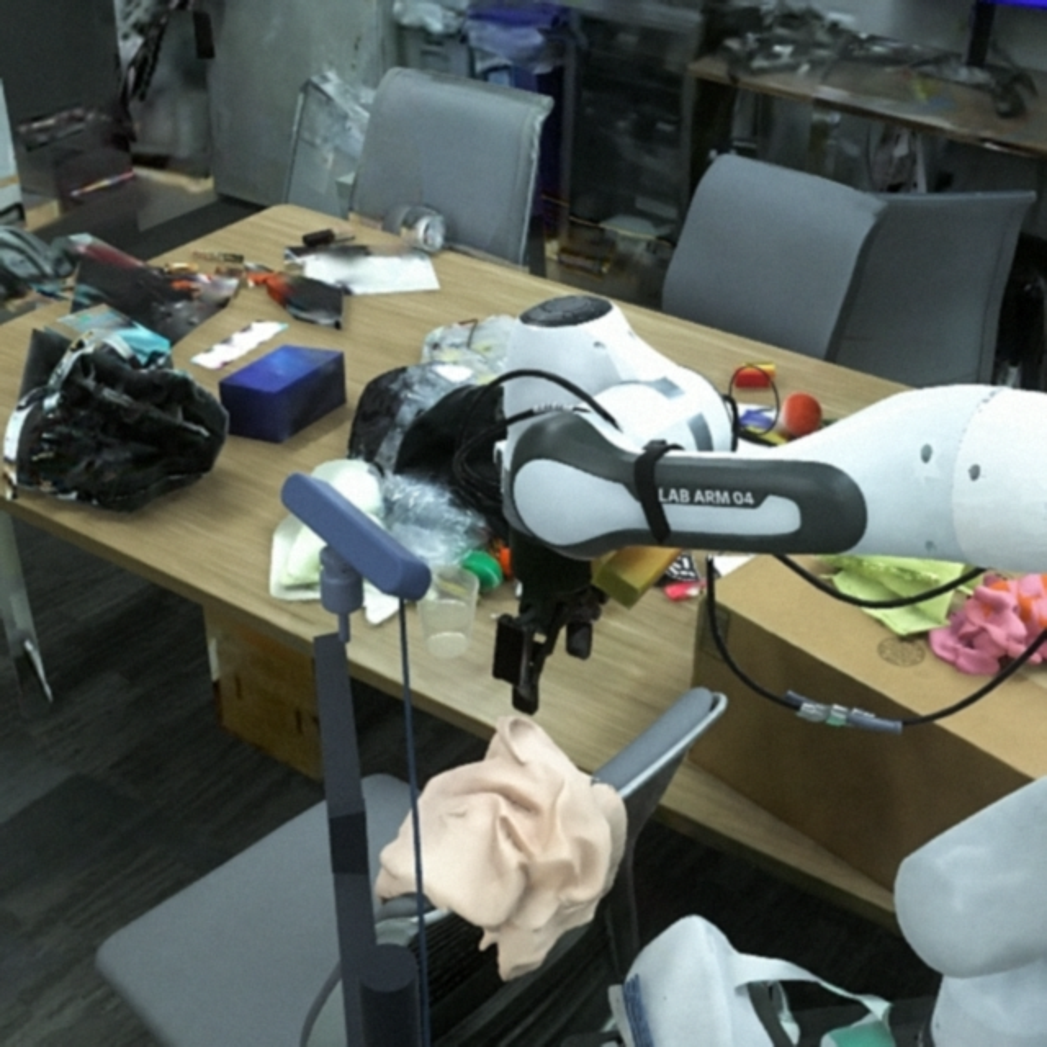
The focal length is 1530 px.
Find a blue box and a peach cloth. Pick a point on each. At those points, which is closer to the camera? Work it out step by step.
Blue box: at (254, 413), depth ≈ 258.0 cm
Peach cloth: at (489, 840), depth ≈ 130.0 cm
Compare the depths: 130.0 < 258.0
Answer: peach cloth
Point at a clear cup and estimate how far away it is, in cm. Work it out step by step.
Pixel: (445, 632)
Opposite edges: (438, 657), (452, 566)
Apparent size = sqrt((452 - 438)^2 + (657 - 566)^2) = 92 px
Actual size ≈ 12.7 cm
Depth = focal length * actual size / apparent size = 1530 * 12.7 / 92 = 211.2 cm
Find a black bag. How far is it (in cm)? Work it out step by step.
Pixel: (61, 434)
Opposite edges: (14, 409), (227, 436)
Apparent size = sqrt((227 - 14)^2 + (436 - 409)^2) = 215 px
Actual size ≈ 32.4 cm
Depth = focal length * actual size / apparent size = 1530 * 32.4 / 215 = 230.6 cm
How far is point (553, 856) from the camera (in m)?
1.270
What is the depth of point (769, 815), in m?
1.864
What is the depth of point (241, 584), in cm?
225.1
